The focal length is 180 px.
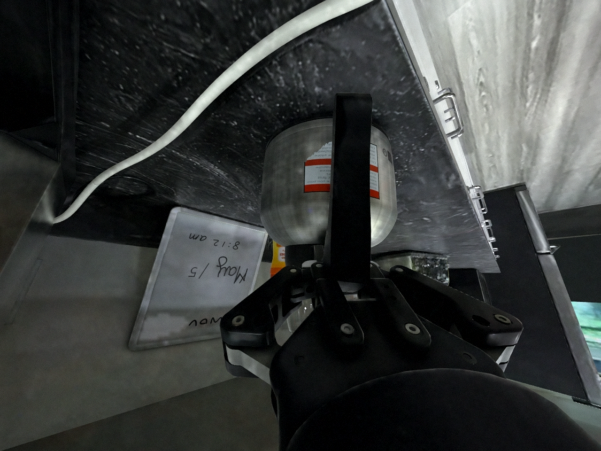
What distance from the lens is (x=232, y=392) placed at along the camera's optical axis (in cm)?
47.9

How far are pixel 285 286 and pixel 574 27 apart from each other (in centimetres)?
147.9

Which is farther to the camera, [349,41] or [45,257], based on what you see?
[45,257]

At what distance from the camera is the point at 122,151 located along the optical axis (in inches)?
10.35

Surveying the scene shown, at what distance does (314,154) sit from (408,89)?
0.345 feet

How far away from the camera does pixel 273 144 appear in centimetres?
19.4

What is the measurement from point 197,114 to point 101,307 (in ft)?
1.681

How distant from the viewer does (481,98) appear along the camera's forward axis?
0.975 m

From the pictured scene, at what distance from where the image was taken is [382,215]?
16.4 cm

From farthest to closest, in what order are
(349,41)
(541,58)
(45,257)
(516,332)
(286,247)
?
(541,58), (45,257), (286,247), (349,41), (516,332)

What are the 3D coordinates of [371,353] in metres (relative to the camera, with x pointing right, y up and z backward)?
(0.026, -0.048, -0.066)

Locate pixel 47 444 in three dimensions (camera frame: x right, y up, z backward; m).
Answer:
(-0.444, -0.383, -0.313)

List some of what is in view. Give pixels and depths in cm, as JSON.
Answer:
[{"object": "small whiteboard", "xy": [191, 283], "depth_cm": 48.1}, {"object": "silver coffee pot", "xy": [348, 197], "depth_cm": 11.1}, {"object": "white power cable", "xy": [89, 188], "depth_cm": 26.1}]

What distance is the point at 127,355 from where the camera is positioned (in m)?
0.412

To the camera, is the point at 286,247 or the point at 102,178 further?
the point at 102,178

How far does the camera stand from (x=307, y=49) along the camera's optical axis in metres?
0.139

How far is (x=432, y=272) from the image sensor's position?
33.61 inches

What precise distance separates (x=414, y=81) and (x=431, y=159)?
131 millimetres
